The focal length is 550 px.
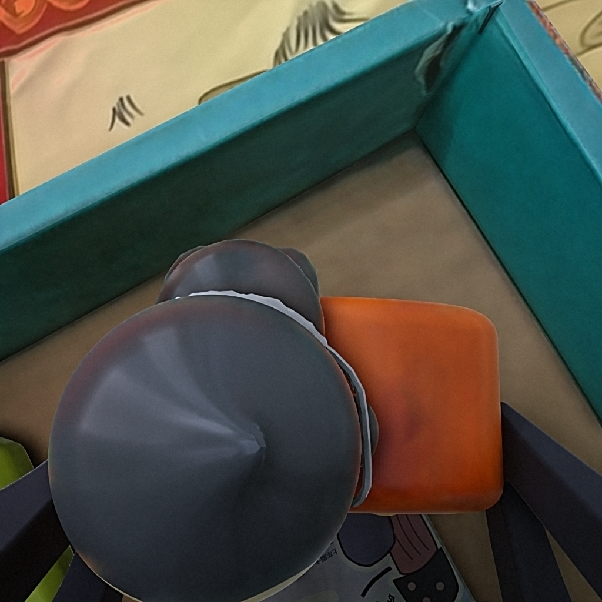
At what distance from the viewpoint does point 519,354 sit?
0.15m

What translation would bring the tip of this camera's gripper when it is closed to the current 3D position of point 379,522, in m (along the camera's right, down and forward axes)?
(0.018, 0.033, 0.033)

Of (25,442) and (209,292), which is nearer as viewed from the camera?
(209,292)

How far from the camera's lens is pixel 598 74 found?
0.17 m

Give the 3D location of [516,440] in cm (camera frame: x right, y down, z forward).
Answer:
(3.6, 2.3, 9.2)

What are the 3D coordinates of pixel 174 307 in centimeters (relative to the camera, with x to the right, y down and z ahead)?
(-1.2, 0.1, 5.4)

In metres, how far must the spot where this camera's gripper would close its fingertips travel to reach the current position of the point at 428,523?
0.06

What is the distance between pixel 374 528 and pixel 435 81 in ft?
0.39

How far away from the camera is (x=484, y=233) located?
160 mm

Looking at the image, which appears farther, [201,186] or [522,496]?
[201,186]

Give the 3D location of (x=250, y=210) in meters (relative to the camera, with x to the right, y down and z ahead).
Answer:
(-0.014, -0.026, 0.156)

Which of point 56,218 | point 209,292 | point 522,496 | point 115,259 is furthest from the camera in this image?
point 115,259

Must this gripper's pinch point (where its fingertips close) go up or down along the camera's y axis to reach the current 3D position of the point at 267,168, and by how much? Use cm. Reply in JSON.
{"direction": "up", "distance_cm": 5.8}

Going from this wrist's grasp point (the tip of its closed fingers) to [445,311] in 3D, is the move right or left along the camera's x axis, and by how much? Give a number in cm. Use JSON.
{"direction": "right", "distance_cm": 1.9}

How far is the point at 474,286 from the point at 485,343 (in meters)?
0.07

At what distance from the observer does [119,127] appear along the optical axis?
0.571 feet

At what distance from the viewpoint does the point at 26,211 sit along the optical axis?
0.367ft

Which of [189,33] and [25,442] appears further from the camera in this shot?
[189,33]

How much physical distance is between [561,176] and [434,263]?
4.6 centimetres

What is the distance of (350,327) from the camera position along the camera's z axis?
0.08 meters

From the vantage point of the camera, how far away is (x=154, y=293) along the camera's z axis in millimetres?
161

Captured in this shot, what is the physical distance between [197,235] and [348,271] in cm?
4.5

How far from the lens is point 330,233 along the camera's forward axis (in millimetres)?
163

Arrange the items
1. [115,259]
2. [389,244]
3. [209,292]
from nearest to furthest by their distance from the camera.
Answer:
[209,292] < [115,259] < [389,244]

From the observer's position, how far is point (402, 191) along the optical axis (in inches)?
6.52

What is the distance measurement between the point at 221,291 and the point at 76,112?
0.14 meters

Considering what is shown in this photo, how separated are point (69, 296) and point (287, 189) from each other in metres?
0.07
